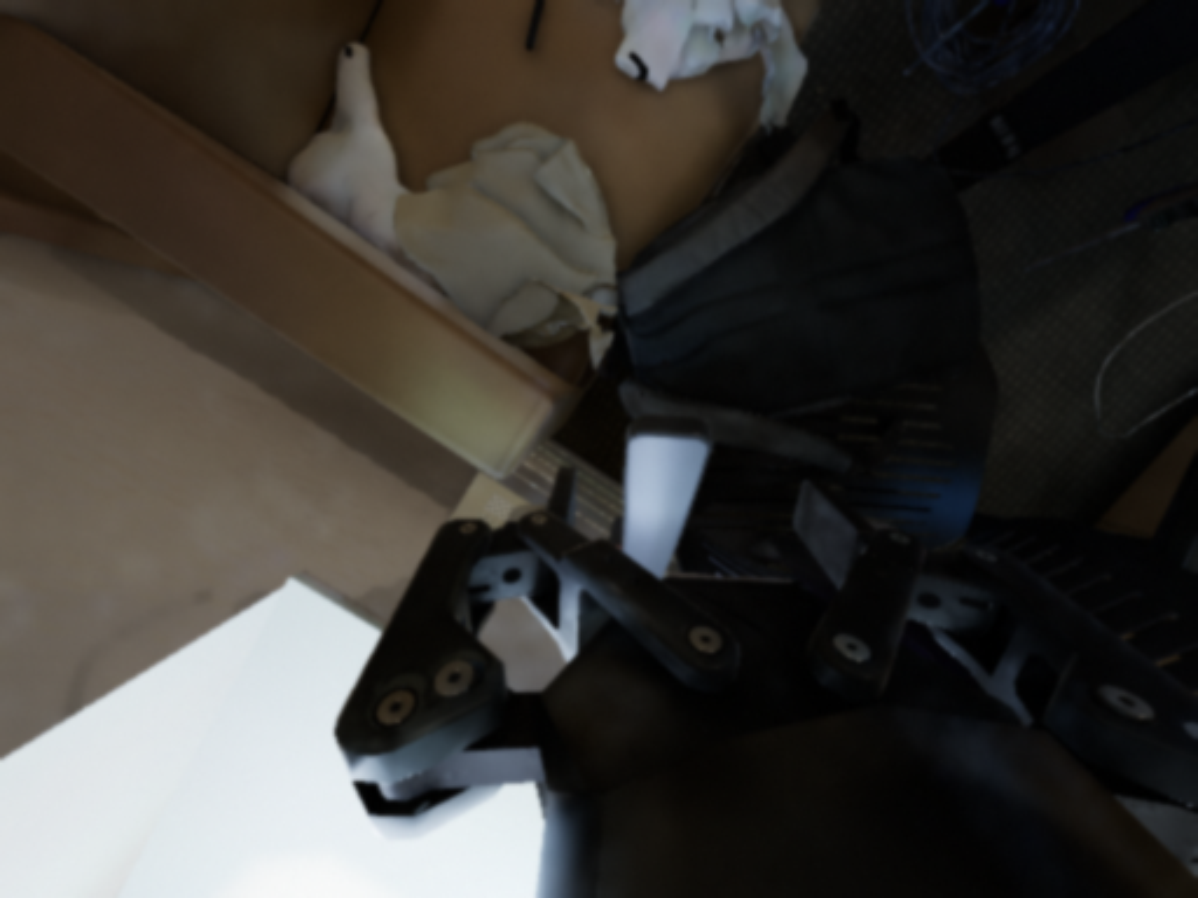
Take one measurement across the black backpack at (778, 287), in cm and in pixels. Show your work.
Physical size: about 42.2 cm
Edges: (709, 198), (900, 443)
Apparent size = sqrt((900 - 709)^2 + (443 - 198)^2) = 311 px
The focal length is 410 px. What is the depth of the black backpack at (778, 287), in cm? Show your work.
Depth = focal length * physical size / apparent size = 410 * 42.2 / 311 = 55.6 cm
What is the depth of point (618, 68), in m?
0.545
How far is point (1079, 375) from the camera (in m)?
1.026
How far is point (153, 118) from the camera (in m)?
0.357
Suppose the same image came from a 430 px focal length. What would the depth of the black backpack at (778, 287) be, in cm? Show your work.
Depth = focal length * physical size / apparent size = 430 * 42.2 / 311 = 58.3 cm
